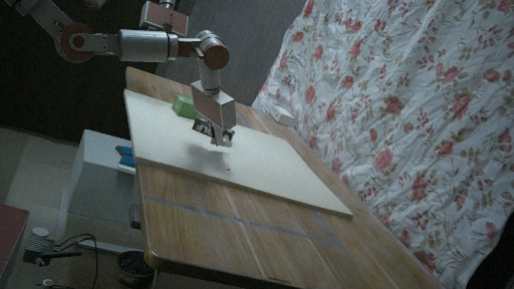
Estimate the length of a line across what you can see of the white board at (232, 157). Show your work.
True size: about 61.7 cm
Endpoints: (128, 125), (327, 187)
Apparent size = sqrt((327 - 128)^2 + (187 - 125)^2) = 208 px
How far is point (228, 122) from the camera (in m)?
1.428
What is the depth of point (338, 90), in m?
1.994
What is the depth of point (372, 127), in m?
1.768
